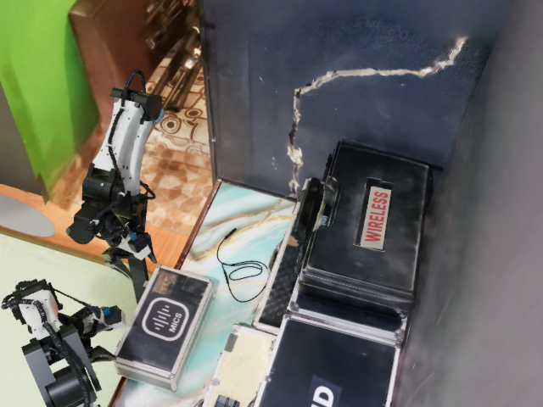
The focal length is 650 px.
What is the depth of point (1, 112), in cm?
241.8
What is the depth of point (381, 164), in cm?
155.8
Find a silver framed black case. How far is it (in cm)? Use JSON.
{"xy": [167, 356], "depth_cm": 145.9}
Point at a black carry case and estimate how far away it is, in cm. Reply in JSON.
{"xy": [383, 242], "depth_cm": 141.1}
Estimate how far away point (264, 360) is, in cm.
146.8
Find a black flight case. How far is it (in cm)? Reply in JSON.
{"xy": [371, 323], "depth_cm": 138.6}
